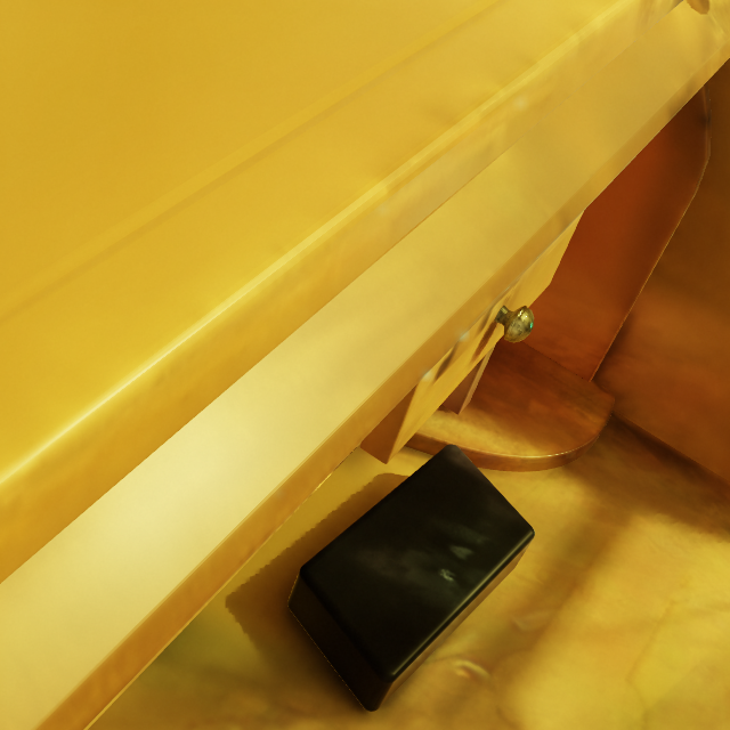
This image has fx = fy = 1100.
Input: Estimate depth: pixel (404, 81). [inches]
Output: 11.4
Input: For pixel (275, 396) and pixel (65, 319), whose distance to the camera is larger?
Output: pixel (275, 396)
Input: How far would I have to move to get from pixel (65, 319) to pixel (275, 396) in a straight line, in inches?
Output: 3.2
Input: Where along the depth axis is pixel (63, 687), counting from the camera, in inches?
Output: 8.5
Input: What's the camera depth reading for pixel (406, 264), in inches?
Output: 12.6
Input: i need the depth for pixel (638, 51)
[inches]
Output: 17.8
